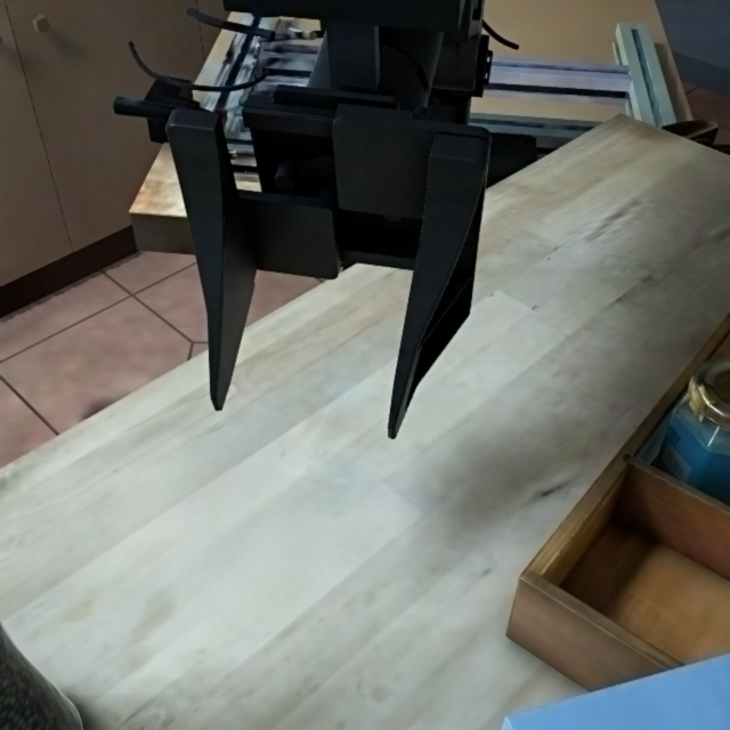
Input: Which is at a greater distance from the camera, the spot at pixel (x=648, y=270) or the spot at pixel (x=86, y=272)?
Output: The spot at pixel (x=86, y=272)
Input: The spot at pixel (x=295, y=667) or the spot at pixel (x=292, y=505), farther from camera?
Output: The spot at pixel (x=292, y=505)
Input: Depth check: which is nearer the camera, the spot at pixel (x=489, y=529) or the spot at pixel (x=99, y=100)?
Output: The spot at pixel (x=489, y=529)
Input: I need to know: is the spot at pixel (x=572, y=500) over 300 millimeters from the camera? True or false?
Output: True
